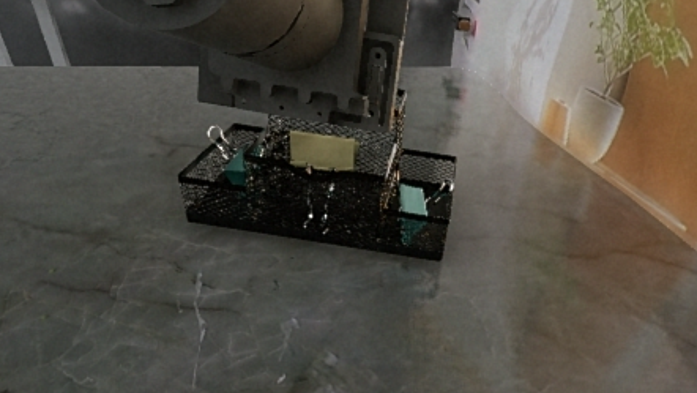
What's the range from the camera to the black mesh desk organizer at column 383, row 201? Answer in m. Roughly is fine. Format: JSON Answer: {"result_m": 0.37}
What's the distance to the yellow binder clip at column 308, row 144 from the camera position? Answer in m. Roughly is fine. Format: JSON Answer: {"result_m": 0.38}
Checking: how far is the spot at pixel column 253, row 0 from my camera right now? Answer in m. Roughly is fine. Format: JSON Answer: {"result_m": 0.16}
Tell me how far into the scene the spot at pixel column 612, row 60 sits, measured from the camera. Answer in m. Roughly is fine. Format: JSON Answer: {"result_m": 0.48}
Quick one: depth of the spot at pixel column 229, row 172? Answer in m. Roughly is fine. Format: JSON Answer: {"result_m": 0.43}
